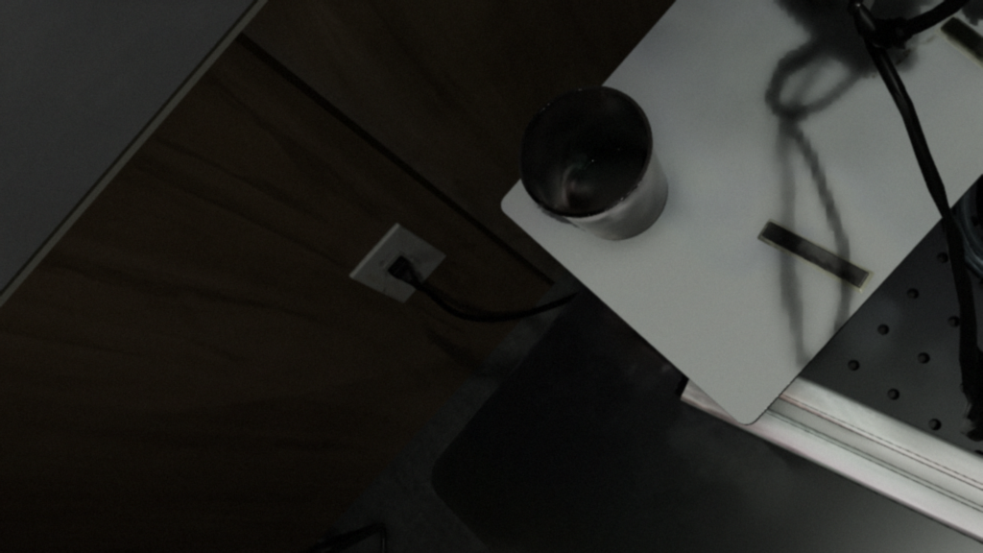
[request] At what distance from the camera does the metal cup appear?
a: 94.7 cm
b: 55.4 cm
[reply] b
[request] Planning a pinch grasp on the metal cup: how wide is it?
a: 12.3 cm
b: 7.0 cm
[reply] b
